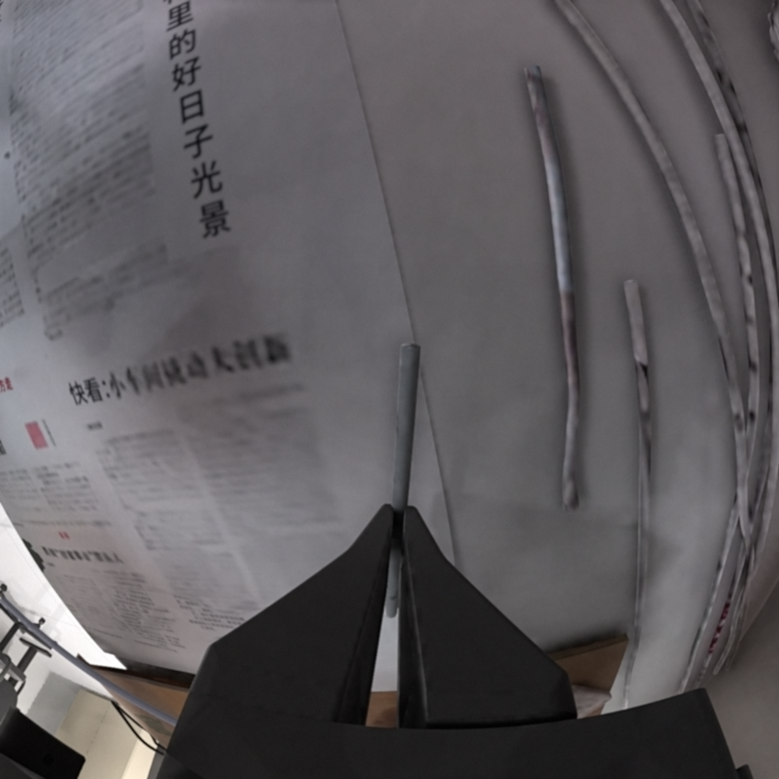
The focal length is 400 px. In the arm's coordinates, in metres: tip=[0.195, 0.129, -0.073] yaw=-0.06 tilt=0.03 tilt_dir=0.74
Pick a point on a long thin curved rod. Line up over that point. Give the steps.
Long thin curved rod: at (663, 163)
Spot straight below the gripper: (400, 474)
Gap right in the picture ≈ 0.075 m
Gap up in the picture ≈ 0.115 m
Picture right, in the arm's axes = (cos(yaw), sin(yaw)) = (cos(-0.06), sin(-0.06)) = (0.998, -0.060)
Picture up, in the arm's axes = (-sin(yaw), cos(yaw)) = (0.060, 0.998)
Move = gap right × picture right + gap up × picture up = 0.075 × (0.998, -0.060) + 0.115 × (0.060, 0.998) = (0.082, 0.110) m
Goal = tip + move = (0.195, 0.129) + (0.082, 0.110) = (0.277, 0.239) m
Distance to move = √(0.082² + 0.110²) = 0.137 m
Already lined up (within 0.02 m)? 0.137 ≥ 0.02, so no
